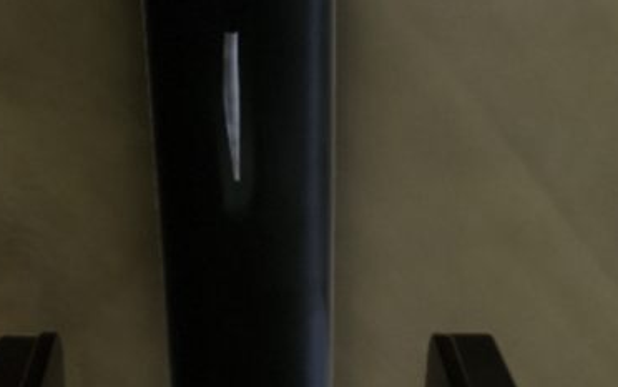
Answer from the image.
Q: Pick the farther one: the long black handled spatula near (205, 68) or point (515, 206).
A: Point (515, 206) is further.
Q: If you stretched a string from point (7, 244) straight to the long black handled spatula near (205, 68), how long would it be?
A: My estimate is 6.7 centimetres.
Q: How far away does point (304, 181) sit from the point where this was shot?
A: It's about 13.6 centimetres away.
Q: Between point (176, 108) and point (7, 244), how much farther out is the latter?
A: Something like 4.3 centimetres.
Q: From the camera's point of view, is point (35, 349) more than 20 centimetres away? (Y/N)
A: N
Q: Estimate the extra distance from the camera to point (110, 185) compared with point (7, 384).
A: Point (110, 185) sits 6.5 centimetres further back.
